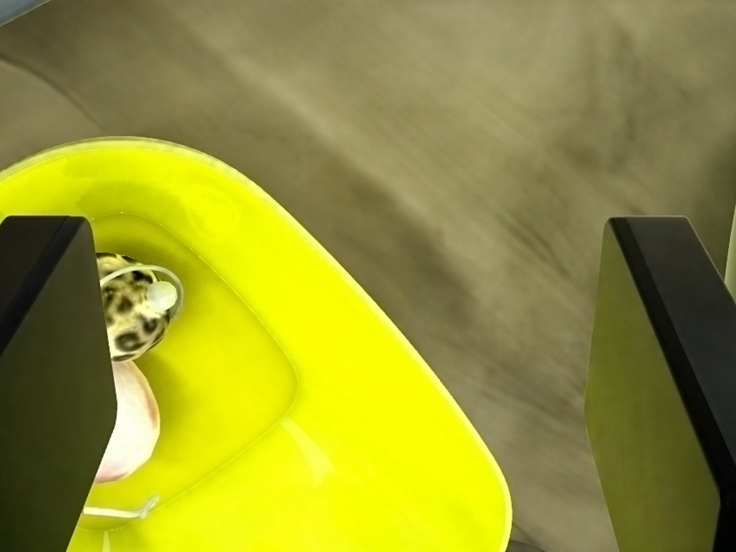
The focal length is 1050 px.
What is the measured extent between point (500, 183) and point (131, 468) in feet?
0.492

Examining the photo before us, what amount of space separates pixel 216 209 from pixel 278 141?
41mm

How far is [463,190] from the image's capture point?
35.0cm

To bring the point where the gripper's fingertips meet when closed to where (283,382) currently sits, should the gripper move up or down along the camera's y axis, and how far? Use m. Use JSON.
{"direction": "down", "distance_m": 0.034}

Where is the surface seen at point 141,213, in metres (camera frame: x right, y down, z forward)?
(-0.070, -0.019, 0.326)

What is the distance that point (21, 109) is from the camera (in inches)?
12.23

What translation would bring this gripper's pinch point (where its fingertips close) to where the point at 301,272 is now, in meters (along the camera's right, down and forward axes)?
(-0.018, -0.004, 0.207)

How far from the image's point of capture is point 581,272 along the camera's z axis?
37.4cm

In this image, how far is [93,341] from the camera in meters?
0.091

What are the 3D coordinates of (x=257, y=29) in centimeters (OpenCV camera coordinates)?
(-3.3, -7.3, 31.2)

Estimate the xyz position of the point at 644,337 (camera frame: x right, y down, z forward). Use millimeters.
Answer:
(20, 4, 74)

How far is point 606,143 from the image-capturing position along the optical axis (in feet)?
1.154

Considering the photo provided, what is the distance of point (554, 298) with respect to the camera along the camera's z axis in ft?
1.238

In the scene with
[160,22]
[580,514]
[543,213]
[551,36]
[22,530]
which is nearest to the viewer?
[22,530]

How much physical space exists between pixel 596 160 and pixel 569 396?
0.096 metres

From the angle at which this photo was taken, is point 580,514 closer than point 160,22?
No

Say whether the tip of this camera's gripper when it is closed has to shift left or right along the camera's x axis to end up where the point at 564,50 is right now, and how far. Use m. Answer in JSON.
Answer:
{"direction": "right", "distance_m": 0.064}

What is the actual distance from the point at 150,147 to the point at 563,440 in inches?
9.18

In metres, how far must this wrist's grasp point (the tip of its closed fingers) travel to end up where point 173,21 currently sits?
0.231

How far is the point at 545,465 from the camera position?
41.4 centimetres

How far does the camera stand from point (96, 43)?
30.6 cm

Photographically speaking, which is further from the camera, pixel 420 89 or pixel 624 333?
pixel 420 89

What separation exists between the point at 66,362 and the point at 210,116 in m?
0.246

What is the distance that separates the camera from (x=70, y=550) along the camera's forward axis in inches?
14.79

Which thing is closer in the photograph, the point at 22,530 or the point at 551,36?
the point at 22,530

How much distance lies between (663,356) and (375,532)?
0.960ft

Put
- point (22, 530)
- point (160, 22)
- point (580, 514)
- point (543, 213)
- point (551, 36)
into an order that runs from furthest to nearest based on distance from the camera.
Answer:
point (580, 514)
point (543, 213)
point (551, 36)
point (160, 22)
point (22, 530)
